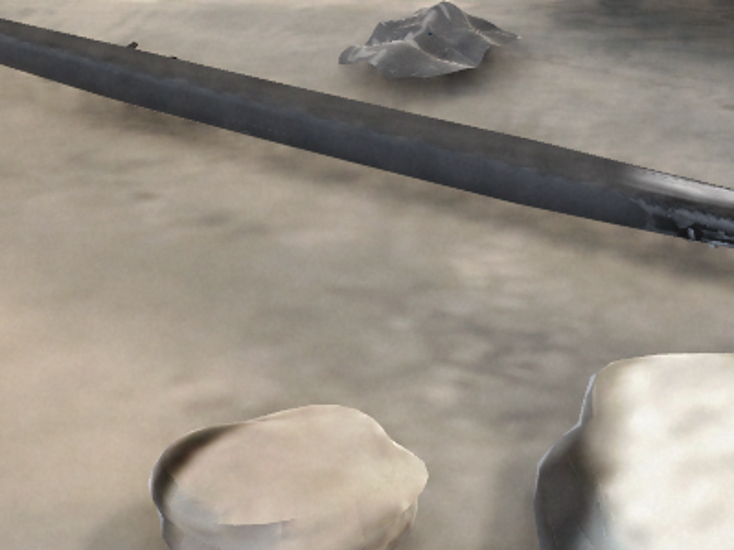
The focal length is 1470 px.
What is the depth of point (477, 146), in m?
0.647
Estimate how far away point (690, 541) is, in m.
0.376
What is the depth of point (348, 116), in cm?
66.7
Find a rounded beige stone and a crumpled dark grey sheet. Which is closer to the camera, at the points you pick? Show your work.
Rounded beige stone: pixel (357, 493), depth ~ 39.2 cm
Crumpled dark grey sheet: pixel (390, 43), depth ~ 80.7 cm
Compare the depths: 39.2 < 80.7
Answer: rounded beige stone
